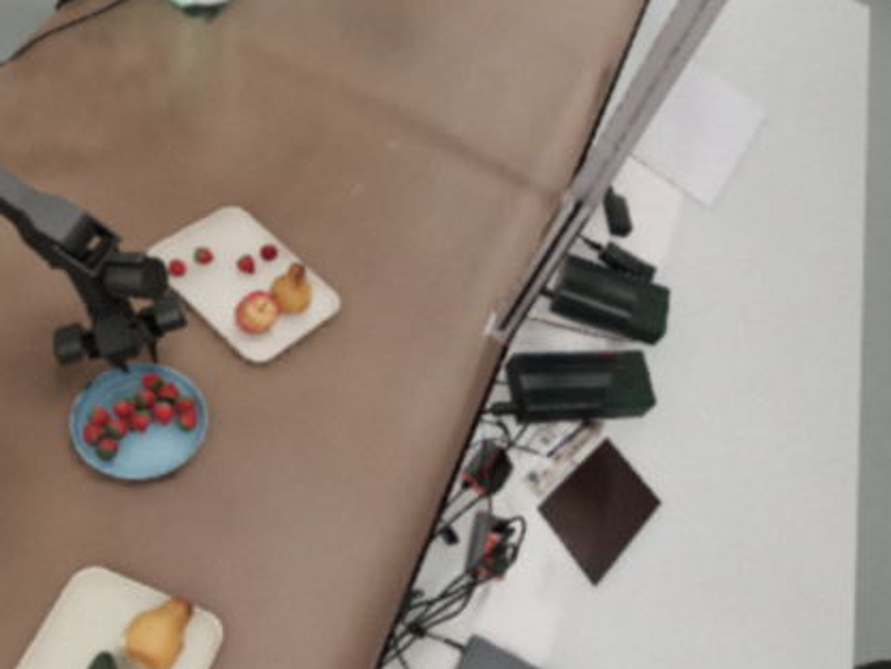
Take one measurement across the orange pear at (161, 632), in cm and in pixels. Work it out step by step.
Real span ≈ 7.5 cm
Edges: (132, 617), (183, 643)
Apparent span = sqrt((183 - 132)^2 + (643 - 617)^2) = 57 px
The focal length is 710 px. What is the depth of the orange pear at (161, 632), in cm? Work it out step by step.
Depth = focal length * real span / apparent span = 710 * 7.5 / 57 = 93.4 cm
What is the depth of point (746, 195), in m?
1.802
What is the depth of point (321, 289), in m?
1.320
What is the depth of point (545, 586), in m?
1.141
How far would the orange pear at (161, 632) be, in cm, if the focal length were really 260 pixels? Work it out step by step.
Depth = focal length * real span / apparent span = 260 * 7.5 / 57 = 34.2 cm
